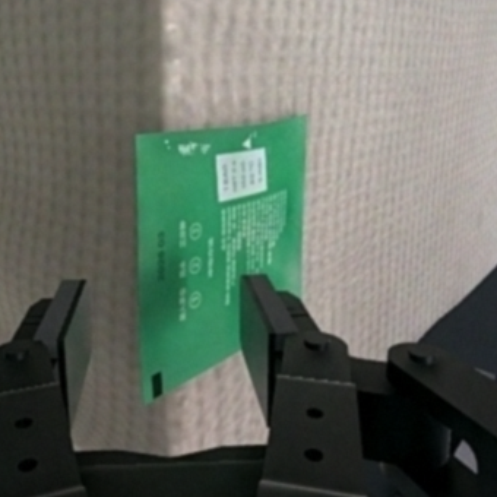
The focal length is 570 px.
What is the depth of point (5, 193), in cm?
27.0
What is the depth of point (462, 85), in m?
0.379
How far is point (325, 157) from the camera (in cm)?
25.0
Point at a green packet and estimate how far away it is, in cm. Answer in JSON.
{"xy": [250, 186], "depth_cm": 20.1}
